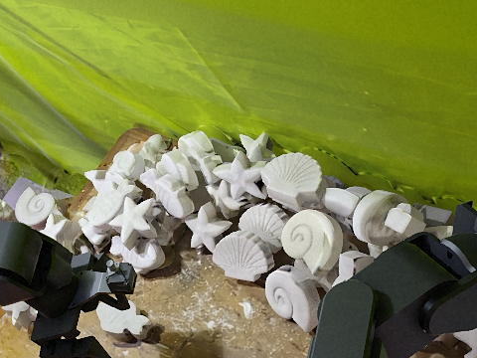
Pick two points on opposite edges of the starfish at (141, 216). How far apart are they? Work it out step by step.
True span ≈ 6.3 cm
Opposite edges: (118, 232), (159, 205)
Span in the image = sqrt((159 - 118)^2 + (232 - 205)^2) = 49 px
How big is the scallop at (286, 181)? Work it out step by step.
True span ≈ 6.6 cm
Opposite edges: (266, 188), (321, 171)
Span in the image = sqrt((321 - 266)^2 + (188 - 171)^2) = 58 px
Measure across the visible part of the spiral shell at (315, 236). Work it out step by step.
True span ≈ 6.2 cm
Opposite edges: (298, 259), (331, 217)
Span in the image = sqrt((331 - 298)^2 + (259 - 217)^2) = 53 px
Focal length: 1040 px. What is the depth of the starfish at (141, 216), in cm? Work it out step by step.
Depth = focal length * true span / span in the image = 1040 * 6.3 / 49 = 133.7 cm
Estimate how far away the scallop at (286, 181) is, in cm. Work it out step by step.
Depth = focal length * true span / span in the image = 1040 * 6.6 / 58 = 118.3 cm
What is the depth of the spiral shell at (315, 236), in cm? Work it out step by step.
Depth = focal length * true span / span in the image = 1040 * 6.2 / 53 = 121.7 cm
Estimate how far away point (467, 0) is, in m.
0.786
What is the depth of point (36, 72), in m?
1.583
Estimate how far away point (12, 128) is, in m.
2.017
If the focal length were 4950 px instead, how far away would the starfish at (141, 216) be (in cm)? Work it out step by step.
Depth = focal length * true span / span in the image = 4950 * 6.3 / 49 = 636.4 cm
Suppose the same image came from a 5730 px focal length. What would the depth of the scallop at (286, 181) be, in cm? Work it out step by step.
Depth = focal length * true span / span in the image = 5730 * 6.6 / 58 = 652.0 cm
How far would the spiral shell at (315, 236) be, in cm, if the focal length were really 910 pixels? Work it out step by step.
Depth = focal length * true span / span in the image = 910 * 6.2 / 53 = 106.5 cm
